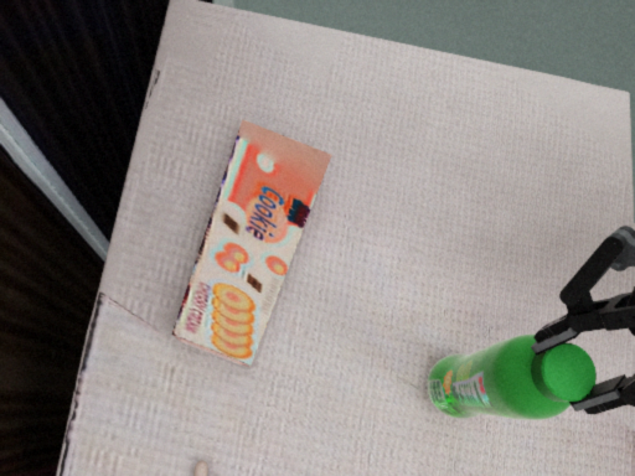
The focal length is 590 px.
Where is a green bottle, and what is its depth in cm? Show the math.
Location: (489, 386)
Edge pixels: (485, 348), (504, 417)
Size in the image = sqrt((504 - 485)**2 + (417 - 348)**2) = 72 px
Actual size ~ 5.7 cm
Distance from the camera = focal length * actual size / size in the image = 590 * 5.7 / 72 = 46.7 cm
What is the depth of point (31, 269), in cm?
72.0
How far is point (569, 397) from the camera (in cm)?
40.6
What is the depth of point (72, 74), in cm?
70.8
